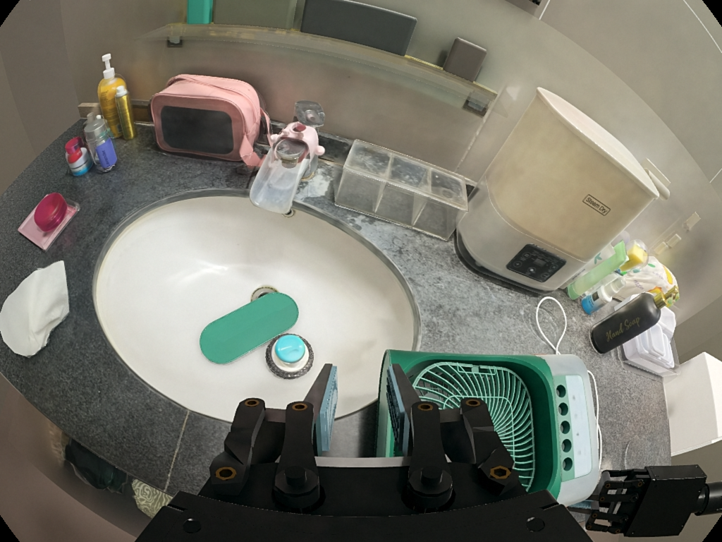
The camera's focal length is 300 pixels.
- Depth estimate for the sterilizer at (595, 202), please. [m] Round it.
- About 0.32 meters
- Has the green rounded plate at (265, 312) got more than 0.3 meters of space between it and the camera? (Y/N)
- Y
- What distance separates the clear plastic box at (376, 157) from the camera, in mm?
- About 482 millimeters
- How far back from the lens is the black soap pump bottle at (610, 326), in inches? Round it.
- About 17 inches
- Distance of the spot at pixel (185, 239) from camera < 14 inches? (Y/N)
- N
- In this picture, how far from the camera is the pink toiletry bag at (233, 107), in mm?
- About 403 millimeters
